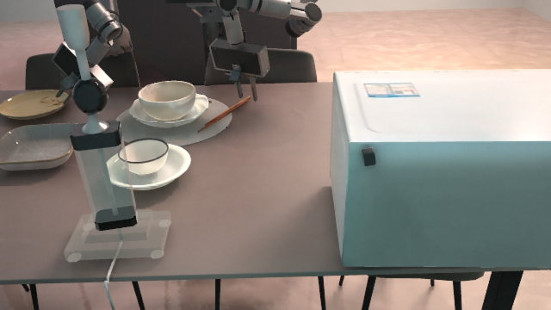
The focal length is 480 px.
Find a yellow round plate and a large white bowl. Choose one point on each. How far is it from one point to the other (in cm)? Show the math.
Yellow round plate: pixel (38, 102), depth ≈ 152.8 cm
Large white bowl: pixel (164, 96), depth ≈ 143.4 cm
Gap across the image ≈ 42.2 cm
Depth gap = 152.8 − 143.4 = 9.4 cm
Distance = √(gap across the image² + depth gap²) = √(42.2² + 9.4²) = 43.2 cm
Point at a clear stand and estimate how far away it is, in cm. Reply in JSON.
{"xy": [95, 232], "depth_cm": 89.4}
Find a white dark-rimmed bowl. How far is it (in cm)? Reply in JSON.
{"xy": [146, 151], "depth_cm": 117.9}
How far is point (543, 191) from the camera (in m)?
0.75
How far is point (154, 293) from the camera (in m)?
1.84
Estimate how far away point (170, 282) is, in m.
1.89
